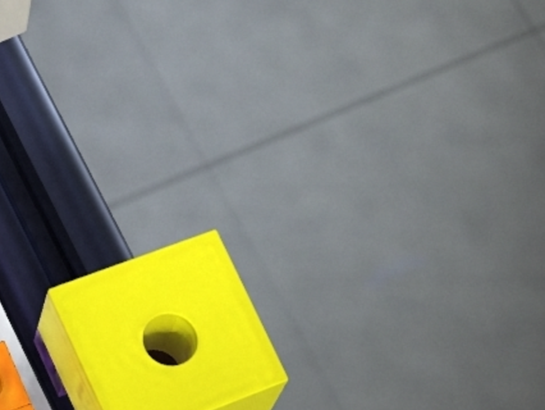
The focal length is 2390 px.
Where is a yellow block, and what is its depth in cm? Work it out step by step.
Pixel: (123, 313)
Edge pixels: (65, 388), (256, 312)
Size in pixels = √((256 − 65)² + (388 − 312)²) = 206 px
Real size ≈ 5.9 cm
Depth = focal length × real size ÷ size in pixels = 2390 × 5.9 ÷ 206 = 68.5 cm
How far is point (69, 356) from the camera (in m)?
0.665
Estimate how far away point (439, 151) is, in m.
1.886
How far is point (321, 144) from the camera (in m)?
1.878
